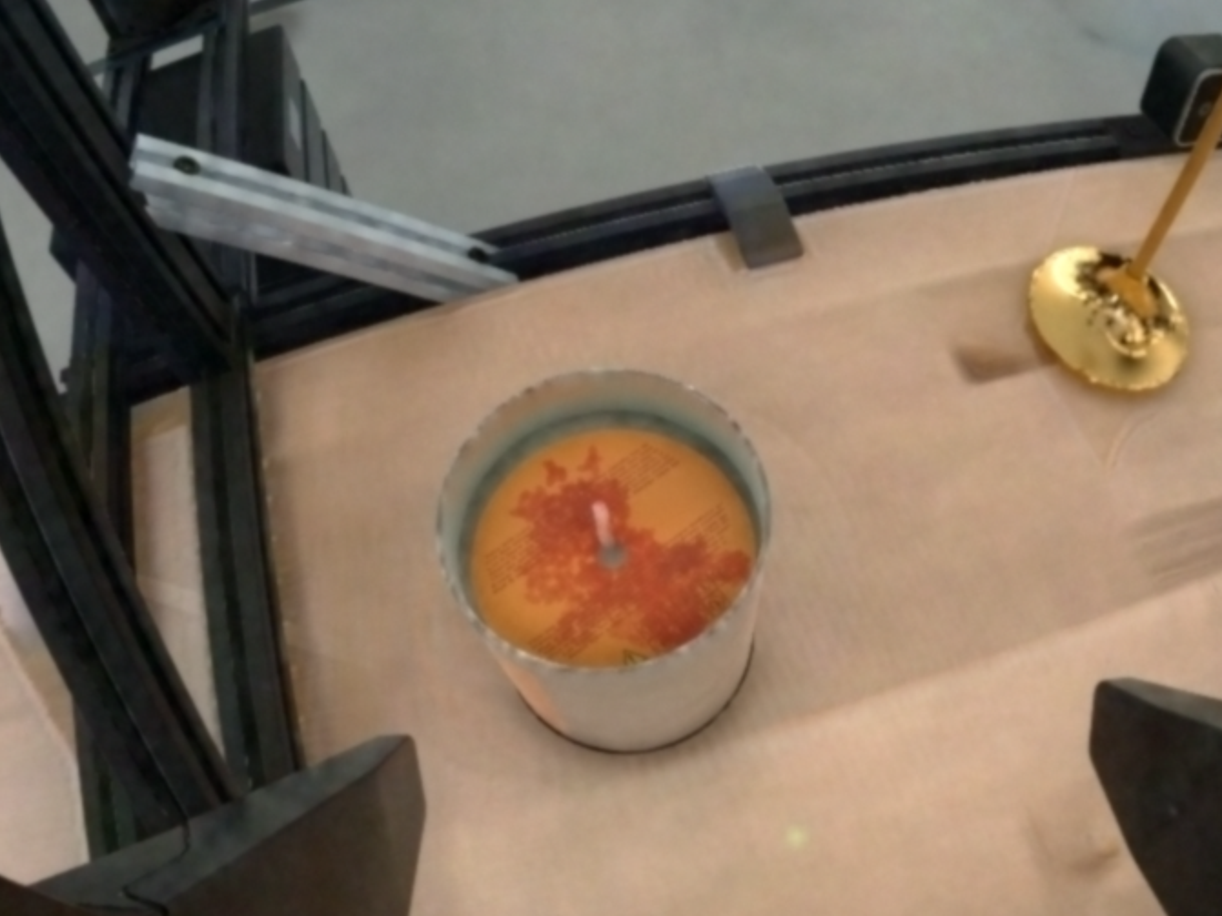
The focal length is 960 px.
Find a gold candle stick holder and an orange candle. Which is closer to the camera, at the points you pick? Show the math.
Gold candle stick holder: at (1080, 325), depth: about 32.4 cm
Orange candle: at (580, 700), depth: about 22.3 cm
Comparison: 22.3 < 32.4
Closer: orange candle
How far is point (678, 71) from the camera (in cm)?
155.9
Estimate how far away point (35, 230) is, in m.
1.51
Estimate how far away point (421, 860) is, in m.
0.27
